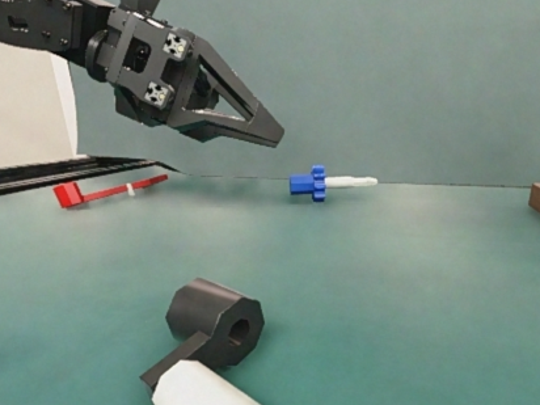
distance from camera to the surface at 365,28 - 39 centimeters.
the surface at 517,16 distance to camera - 33 centimeters.
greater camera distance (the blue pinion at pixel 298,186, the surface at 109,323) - The blue pinion at pixel 298,186.
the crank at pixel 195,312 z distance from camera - 11 centimeters.
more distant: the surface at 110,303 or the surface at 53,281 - The surface at 53,281.
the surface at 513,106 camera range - 34 centimeters.
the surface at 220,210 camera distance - 31 centimeters.
